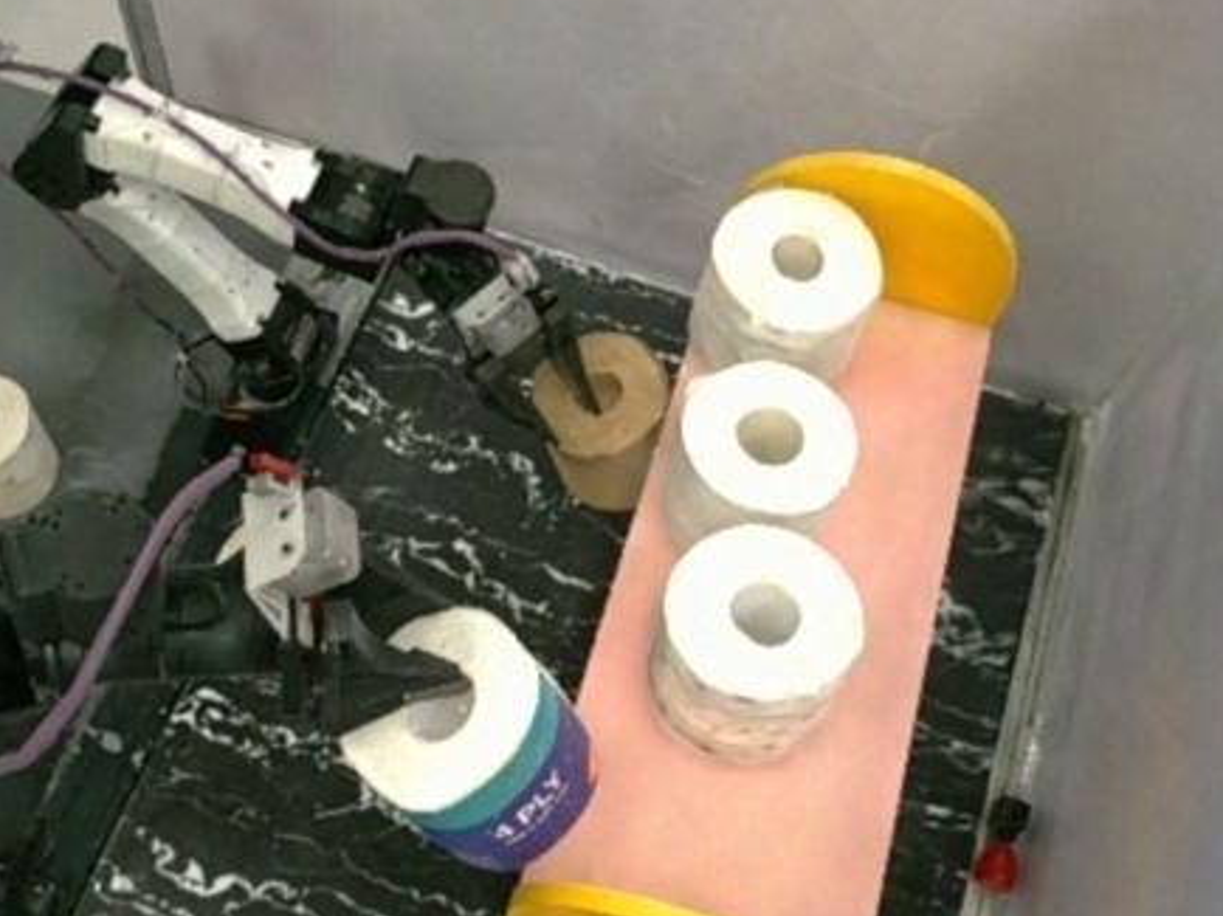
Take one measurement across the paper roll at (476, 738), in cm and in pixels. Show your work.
True size ≈ 10.3 cm
Edges: (401, 814), (544, 671)
Apparent size = √((544 - 401)² + (814 - 671)²) = 202 px
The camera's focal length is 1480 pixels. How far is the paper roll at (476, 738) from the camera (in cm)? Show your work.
Distance = focal length · true size / apparent size = 1480 · 10.3 / 202 = 75.5 cm
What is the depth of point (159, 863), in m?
1.27
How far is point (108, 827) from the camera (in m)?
1.29
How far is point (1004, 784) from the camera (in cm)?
132.5
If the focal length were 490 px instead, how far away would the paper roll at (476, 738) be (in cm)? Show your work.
Distance = focal length · true size / apparent size = 490 · 10.3 / 202 = 25.0 cm
